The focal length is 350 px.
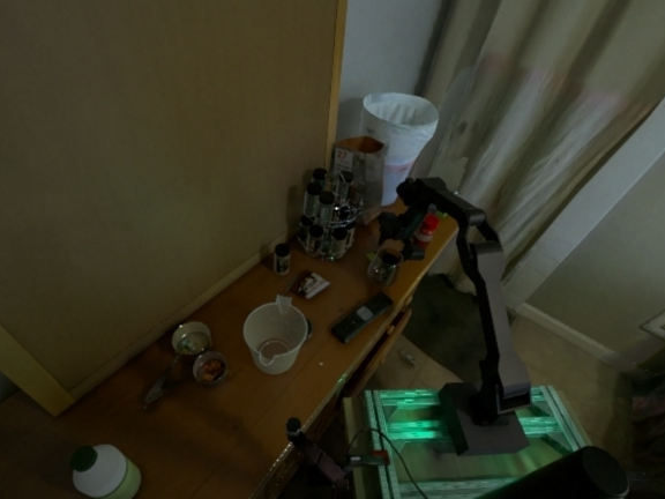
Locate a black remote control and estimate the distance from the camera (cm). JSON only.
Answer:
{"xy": [340, 330], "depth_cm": 86.4}

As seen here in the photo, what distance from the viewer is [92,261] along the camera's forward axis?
22.62 inches

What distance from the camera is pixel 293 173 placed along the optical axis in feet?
3.119

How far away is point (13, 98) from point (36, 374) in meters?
0.461

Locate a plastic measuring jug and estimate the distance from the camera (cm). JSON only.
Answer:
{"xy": [285, 334], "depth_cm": 84.0}

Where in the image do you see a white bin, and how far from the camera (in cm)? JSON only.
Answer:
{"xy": [408, 128], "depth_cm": 102.2}

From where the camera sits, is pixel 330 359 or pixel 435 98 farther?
pixel 435 98

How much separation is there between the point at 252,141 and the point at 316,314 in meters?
0.459

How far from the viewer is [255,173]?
0.820 metres

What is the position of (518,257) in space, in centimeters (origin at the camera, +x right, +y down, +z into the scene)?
(92.7, 3.8, 180.5)

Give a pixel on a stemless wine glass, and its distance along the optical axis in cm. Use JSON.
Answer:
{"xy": [389, 278], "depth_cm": 95.6}

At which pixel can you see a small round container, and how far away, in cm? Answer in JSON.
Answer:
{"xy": [216, 356], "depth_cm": 77.7}

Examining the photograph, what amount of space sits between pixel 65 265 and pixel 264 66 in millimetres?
518

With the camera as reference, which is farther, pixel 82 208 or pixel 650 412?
pixel 650 412

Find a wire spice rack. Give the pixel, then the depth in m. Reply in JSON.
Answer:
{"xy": [324, 248], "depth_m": 1.071}

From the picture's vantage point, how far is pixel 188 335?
815 mm

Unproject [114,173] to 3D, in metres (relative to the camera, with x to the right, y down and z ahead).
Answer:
(-0.352, -0.121, 0.539)

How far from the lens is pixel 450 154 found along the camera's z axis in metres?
1.706

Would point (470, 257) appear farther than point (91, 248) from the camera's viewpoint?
Yes

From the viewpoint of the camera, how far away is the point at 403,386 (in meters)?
1.749

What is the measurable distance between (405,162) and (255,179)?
0.531 m

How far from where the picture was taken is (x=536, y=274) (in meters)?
1.983

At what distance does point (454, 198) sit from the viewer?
0.835m
